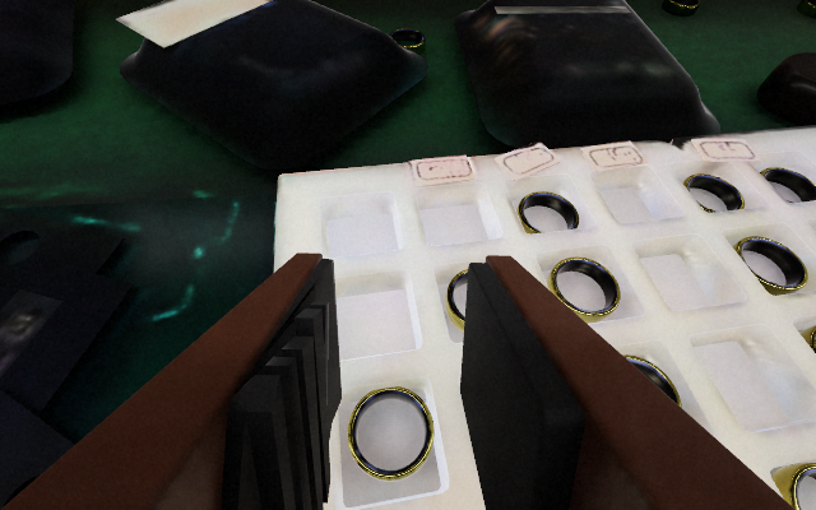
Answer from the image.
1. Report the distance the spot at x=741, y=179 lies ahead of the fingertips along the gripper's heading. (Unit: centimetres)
That'd be 9.7 cm.
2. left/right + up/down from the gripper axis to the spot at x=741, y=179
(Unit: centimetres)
Aligning the claw with the spot at x=741, y=179 in the end effector's frame takes 13.8 cm right and 1.4 cm up.
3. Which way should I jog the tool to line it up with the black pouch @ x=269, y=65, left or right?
Left, judging by the image.
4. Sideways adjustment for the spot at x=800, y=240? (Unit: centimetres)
I'd say 14.3 cm right.
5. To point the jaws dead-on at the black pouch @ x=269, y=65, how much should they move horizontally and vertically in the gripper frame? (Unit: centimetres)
The gripper should go 6.1 cm left and 6.1 cm up.
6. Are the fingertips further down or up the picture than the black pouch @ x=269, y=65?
In the picture, the fingertips appear further down.
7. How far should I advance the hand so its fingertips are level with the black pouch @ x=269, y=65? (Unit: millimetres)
134 mm from the fingertips.
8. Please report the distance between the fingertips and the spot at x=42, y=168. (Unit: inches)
I estimate 8.1 in.
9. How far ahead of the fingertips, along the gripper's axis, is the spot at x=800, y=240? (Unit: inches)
Looks like 2.8 in.
